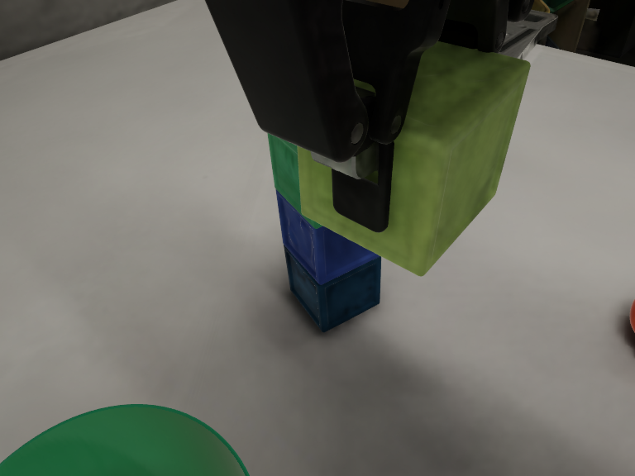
Q: Please tell me the depth of the dark blue block at pixel 337,297 as seen from the camera. In cm, please. Round it.
A: 38cm
Q: Need depth of pixel 351,197 from the camera. In cm, please. Round it.
A: 17cm
Q: What's the distance to pixel 6,264 from the camera position in cm? Round it.
A: 47cm
Q: Which is farther from the spot the photo was taken from, pixel 188,396 or pixel 23,153?
A: pixel 23,153
